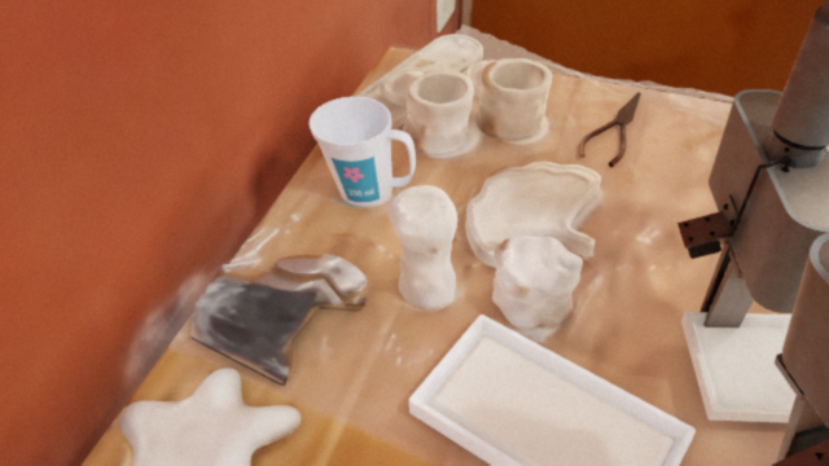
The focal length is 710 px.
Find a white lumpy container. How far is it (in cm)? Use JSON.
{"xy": [549, 281], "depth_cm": 61.9}
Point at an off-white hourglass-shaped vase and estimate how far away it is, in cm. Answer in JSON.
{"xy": [433, 276], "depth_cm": 64.3}
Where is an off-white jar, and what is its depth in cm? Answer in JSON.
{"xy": [428, 106], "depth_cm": 79.4}
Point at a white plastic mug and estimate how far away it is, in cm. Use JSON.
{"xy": [364, 143], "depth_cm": 71.5}
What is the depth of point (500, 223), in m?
0.733
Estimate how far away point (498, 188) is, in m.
0.773
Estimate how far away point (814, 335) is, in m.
0.344
